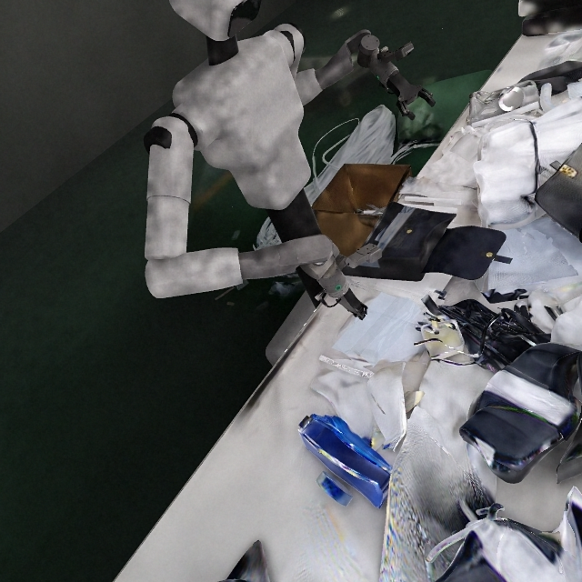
What's the depth of the black handbag seen at column 416, row 245 in this frame? Answer: Depth: 1064 millimeters.
Guess how far the pale blue sheet seen at column 382, row 322 is from the lens. Answer: Around 1028 millimeters.
Could you check which is nearer to the camera, the wrapped black bag seen at column 525, row 399 or the spot at column 532, row 268? Answer: Closer: the wrapped black bag seen at column 525, row 399
nearer the camera? the translucent whitish sheet seen at column 341, row 394 or the spot at column 341, row 233 Answer: Closer: the translucent whitish sheet seen at column 341, row 394
Which has the larger depth value, the spot at column 360, row 260 or the spot at column 398, row 473? Answer: That's the spot at column 360, row 260.
